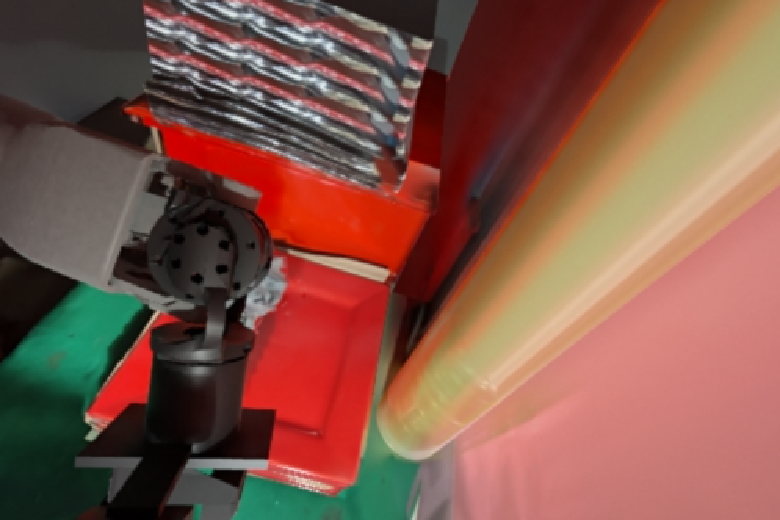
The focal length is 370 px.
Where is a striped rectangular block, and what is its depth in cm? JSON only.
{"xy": [226, 52], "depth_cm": 31.8}
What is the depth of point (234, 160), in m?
0.466
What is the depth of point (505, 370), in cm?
28.4
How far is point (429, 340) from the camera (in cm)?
35.0
